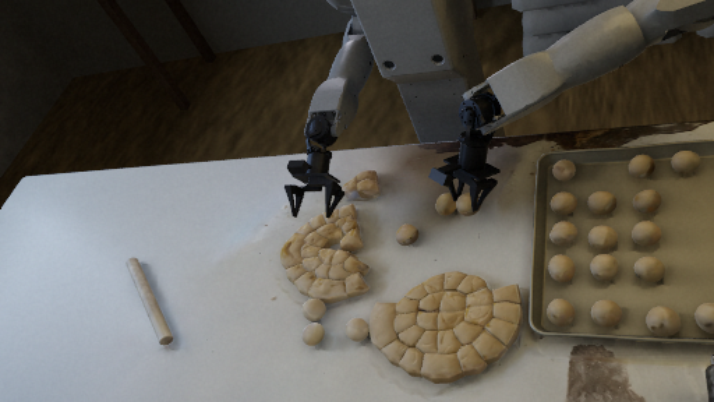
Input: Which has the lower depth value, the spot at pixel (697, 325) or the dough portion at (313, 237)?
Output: spot at pixel (697, 325)
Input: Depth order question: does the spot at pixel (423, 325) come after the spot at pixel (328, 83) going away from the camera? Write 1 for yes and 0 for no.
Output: 0
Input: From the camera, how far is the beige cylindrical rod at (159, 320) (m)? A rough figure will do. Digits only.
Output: 1.5
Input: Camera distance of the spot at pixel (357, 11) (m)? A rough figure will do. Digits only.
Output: 1.3
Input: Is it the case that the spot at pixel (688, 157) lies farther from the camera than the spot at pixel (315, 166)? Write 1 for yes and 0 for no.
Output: 0
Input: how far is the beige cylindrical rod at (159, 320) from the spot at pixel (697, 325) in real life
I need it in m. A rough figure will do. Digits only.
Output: 1.2
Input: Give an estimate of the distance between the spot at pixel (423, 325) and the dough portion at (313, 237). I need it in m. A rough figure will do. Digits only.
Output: 0.4
